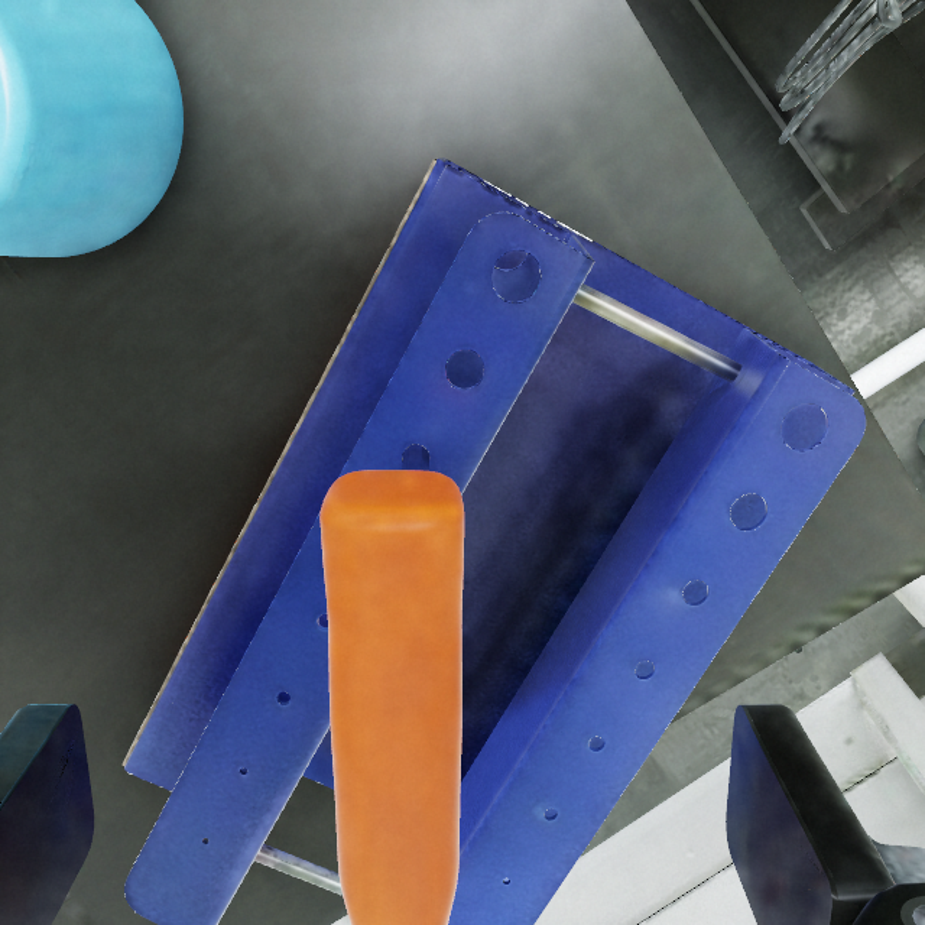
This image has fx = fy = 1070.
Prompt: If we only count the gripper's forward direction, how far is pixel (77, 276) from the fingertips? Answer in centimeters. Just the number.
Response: 15.9

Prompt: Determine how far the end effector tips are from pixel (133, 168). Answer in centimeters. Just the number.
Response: 16.6

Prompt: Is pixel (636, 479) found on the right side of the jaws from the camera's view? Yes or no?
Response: Yes.

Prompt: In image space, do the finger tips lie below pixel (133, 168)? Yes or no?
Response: Yes.

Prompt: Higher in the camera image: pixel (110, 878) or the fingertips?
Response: The fingertips.

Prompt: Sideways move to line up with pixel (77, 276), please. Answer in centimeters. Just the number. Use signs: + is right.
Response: -9.9

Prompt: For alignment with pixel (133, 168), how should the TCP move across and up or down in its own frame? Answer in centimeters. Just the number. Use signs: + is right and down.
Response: (-7.2, -7.1)

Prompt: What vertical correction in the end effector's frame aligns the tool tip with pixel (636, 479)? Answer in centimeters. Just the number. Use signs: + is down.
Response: 1.7

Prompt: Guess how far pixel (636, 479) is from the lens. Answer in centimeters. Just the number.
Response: 31.1

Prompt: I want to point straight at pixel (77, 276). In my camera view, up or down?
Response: up

